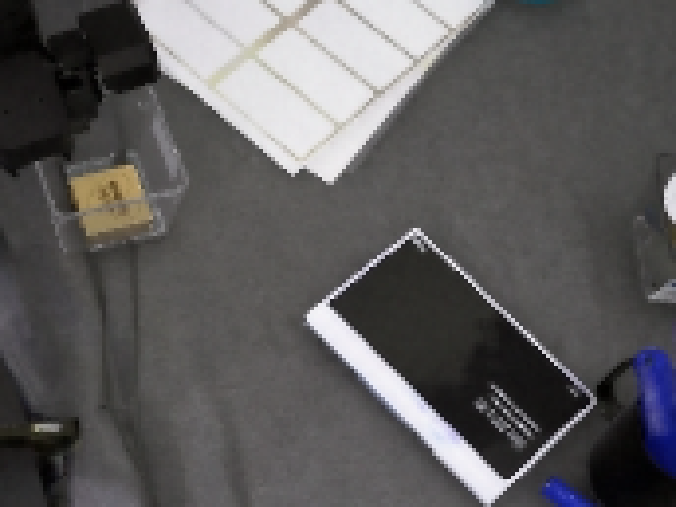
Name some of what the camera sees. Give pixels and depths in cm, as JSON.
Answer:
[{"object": "flat rectangular box", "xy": [473, 426], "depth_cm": 84.5}, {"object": "black cup", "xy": [646, 505], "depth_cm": 79.9}, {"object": "white label sheets", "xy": [273, 53], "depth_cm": 100.1}]

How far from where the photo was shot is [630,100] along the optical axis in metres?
1.052

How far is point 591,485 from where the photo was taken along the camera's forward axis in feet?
2.757

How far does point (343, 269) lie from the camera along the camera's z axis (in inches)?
35.95

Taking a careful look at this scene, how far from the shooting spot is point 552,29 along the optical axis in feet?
3.534

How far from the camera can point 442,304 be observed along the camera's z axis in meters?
0.892

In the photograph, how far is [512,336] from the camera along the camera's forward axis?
890mm

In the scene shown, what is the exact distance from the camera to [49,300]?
84.0 centimetres
